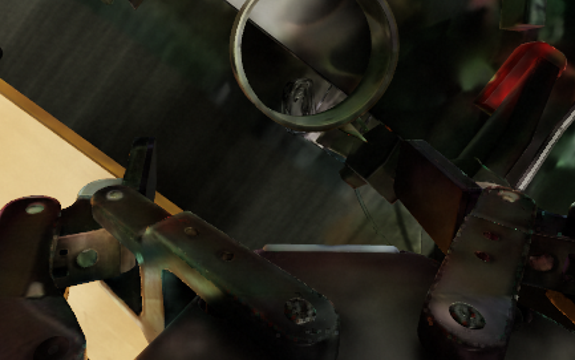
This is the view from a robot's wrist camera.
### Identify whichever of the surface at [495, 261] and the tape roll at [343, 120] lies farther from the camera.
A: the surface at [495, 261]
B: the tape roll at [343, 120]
B

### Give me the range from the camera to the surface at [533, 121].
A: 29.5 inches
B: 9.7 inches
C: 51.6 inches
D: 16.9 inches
B

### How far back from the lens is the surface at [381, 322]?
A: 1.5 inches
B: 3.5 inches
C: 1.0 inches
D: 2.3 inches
B

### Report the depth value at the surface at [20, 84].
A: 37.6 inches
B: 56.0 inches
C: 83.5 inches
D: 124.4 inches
A

